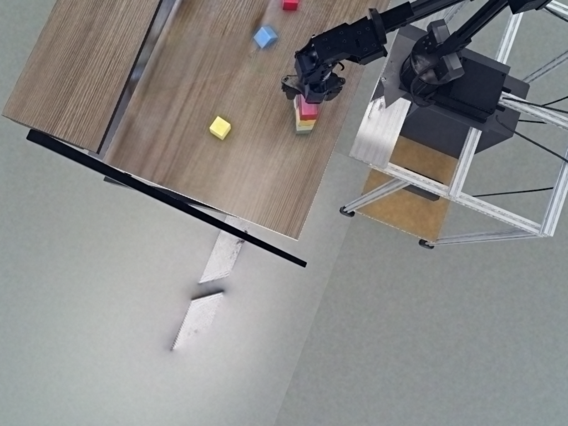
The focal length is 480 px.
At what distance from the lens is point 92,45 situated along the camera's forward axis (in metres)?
0.805

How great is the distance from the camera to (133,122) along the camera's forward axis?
0.932m

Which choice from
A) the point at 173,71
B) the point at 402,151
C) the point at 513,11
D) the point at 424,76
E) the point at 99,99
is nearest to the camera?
the point at 513,11

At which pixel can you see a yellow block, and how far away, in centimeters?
(218, 126), 91.3 centimeters

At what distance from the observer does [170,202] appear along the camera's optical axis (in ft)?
3.542

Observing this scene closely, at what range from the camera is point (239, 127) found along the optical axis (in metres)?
0.948

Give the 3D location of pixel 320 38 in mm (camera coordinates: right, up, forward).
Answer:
(49, 234, 641)

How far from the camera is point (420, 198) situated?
5.022 feet

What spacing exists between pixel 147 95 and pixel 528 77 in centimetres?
103.9

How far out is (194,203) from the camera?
3.458 ft

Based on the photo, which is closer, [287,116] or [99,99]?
[99,99]

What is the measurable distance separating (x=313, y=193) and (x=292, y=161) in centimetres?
7.7

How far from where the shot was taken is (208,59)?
0.957 meters

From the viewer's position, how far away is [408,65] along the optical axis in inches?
36.39

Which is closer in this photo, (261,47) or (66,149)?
(66,149)

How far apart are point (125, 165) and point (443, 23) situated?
2.105ft

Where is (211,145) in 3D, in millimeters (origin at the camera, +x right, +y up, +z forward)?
(-142, 132, 940)

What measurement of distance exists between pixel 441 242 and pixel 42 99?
116.0cm
